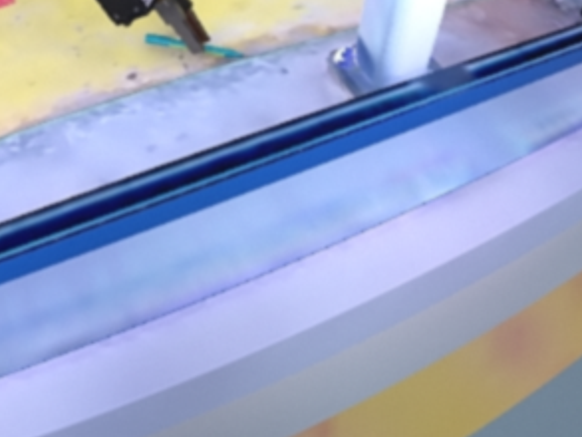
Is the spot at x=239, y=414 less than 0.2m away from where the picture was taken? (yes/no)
no
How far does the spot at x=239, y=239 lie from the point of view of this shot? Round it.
0.42m
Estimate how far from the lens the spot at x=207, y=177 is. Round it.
0.40m
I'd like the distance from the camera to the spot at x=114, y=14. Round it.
0.55m
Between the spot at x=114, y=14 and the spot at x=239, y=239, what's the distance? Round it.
0.29m
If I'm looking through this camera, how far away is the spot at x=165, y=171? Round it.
0.41m
